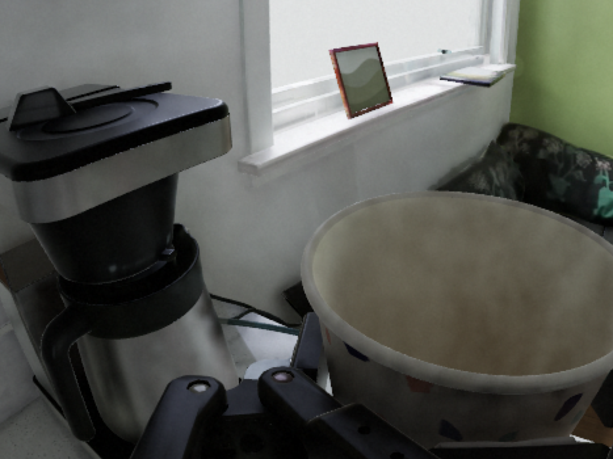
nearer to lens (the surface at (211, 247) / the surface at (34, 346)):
the surface at (34, 346)
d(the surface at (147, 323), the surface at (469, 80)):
1.265 m
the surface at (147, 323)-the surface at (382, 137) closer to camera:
the surface at (147, 323)
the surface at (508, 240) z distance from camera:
0.153 m
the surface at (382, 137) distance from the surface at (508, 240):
1.042 m
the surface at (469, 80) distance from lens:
1.363 m
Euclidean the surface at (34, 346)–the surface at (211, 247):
0.381 m
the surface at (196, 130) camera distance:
0.331 m
